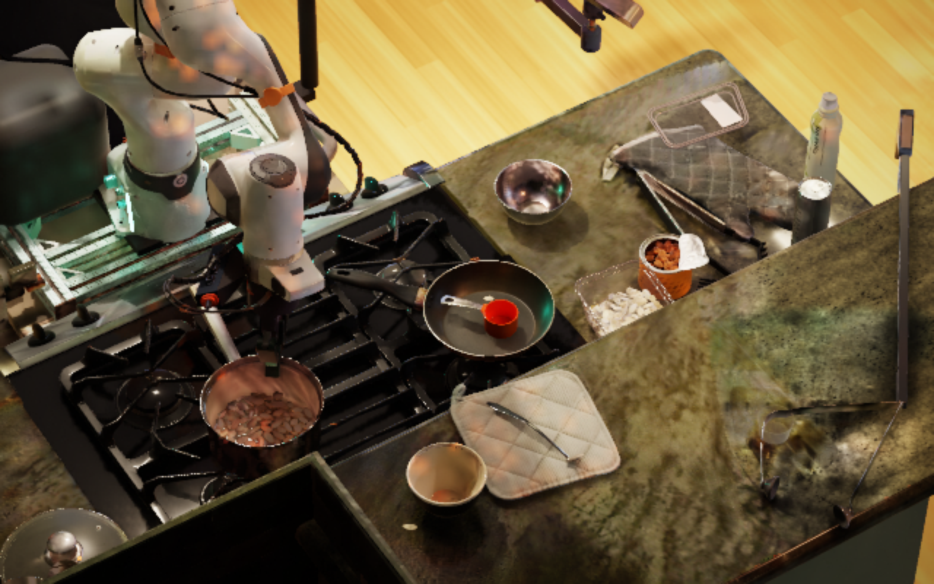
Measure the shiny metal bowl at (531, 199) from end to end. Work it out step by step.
Physical size: about 12.3 cm
Opposite edges: (495, 191), (571, 191)
Apparent size = 571 - 495 = 76 px
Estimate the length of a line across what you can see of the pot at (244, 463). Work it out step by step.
Physical size: about 18.1 cm
Opposite edges: (199, 395), (323, 398)
Apparent size = sqrt((323 - 199)^2 + (398 - 395)^2) = 124 px
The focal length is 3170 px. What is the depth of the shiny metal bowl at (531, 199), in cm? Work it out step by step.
Depth = focal length * physical size / apparent size = 3170 * 12.3 / 76 = 513.0 cm
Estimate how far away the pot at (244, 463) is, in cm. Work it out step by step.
Depth = focal length * physical size / apparent size = 3170 * 18.1 / 124 = 462.7 cm
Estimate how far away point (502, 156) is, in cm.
520.7
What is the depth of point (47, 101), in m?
5.09
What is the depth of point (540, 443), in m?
4.56
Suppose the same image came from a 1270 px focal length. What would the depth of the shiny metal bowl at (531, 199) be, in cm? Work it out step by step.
Depth = focal length * physical size / apparent size = 1270 * 12.3 / 76 = 205.5 cm
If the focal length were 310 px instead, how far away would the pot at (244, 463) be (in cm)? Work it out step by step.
Depth = focal length * physical size / apparent size = 310 * 18.1 / 124 = 45.2 cm
